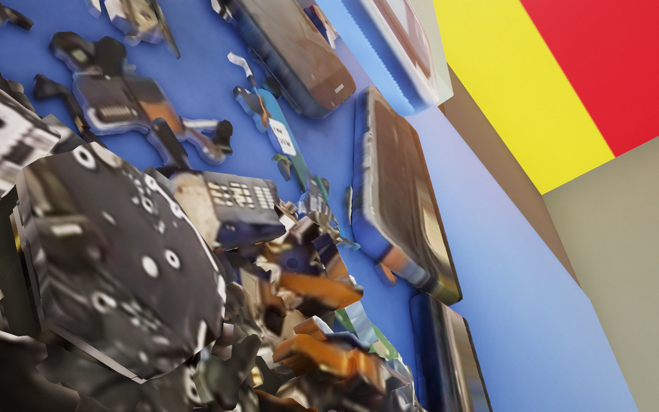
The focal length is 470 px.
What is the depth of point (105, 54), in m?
0.128
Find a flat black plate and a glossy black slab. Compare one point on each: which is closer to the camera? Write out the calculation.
Flat black plate: pixel (140, 254), depth: about 7.6 cm
Glossy black slab: pixel (434, 334), depth: about 18.3 cm
Depths: 7.6 < 18.3
Answer: flat black plate
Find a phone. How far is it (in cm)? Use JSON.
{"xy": [388, 189], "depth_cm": 21.5}
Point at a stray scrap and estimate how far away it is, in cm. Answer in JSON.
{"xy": [142, 101], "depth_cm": 13.0}
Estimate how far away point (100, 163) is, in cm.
8.0
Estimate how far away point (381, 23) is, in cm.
13.8
